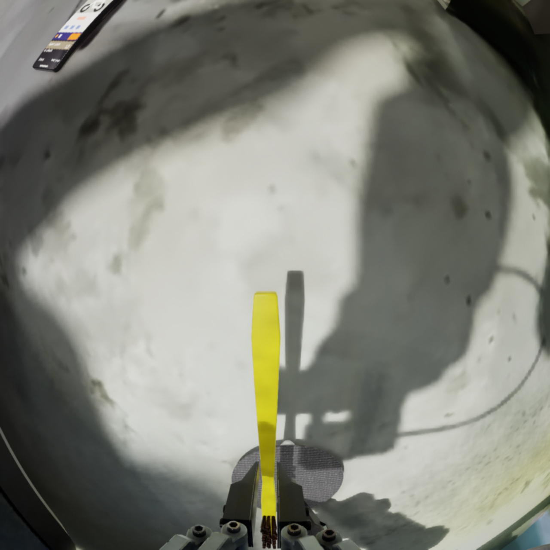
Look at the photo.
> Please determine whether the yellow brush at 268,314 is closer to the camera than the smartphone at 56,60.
yes
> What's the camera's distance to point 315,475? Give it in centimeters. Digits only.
19.8
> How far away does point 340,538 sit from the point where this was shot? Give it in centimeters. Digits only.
6.3
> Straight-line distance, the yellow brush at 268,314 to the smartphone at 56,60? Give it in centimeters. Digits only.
35.4
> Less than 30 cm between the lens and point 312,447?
yes
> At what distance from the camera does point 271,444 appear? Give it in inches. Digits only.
4.9
